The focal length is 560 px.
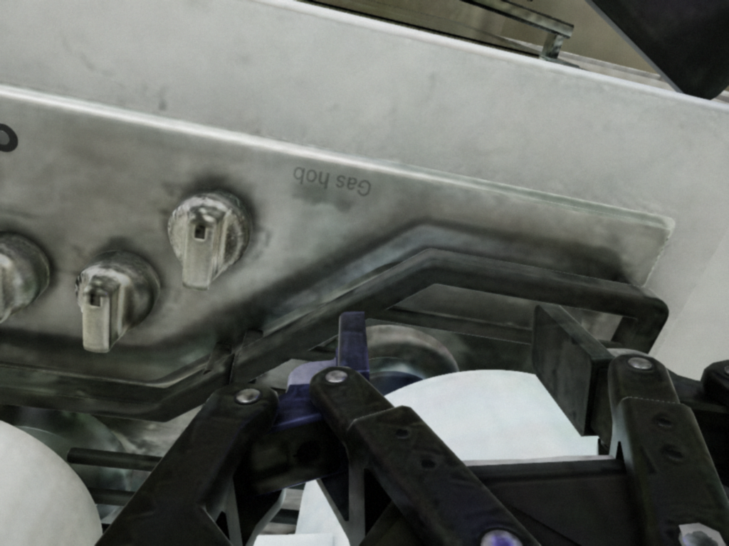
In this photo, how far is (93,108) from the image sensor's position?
291 mm

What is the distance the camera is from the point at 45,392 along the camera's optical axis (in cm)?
32.5

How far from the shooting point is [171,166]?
306 mm

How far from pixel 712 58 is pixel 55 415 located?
608mm

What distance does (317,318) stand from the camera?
316 millimetres

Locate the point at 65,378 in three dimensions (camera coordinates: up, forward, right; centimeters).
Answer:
(-6.4, 33.7, -18.0)

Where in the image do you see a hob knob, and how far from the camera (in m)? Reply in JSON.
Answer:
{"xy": [212, 241], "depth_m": 0.280}

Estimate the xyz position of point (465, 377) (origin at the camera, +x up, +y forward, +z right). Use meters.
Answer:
(-0.058, 0.312, 0.056)

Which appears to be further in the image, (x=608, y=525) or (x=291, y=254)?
(x=291, y=254)

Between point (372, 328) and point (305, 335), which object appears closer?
point (305, 335)

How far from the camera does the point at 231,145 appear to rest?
302 mm

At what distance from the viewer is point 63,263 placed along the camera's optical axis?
0.329 m

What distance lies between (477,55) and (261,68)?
0.113m

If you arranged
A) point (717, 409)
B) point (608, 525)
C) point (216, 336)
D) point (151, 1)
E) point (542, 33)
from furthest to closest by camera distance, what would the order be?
point (542, 33) > point (216, 336) > point (151, 1) > point (717, 409) > point (608, 525)

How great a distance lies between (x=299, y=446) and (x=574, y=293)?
9.29 inches

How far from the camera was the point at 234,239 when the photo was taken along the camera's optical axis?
0.305m

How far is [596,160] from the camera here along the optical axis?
1.069 ft

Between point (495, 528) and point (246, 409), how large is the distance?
5.5cm

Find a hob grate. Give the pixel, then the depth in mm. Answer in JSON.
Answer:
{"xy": [567, 291], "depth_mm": 312}
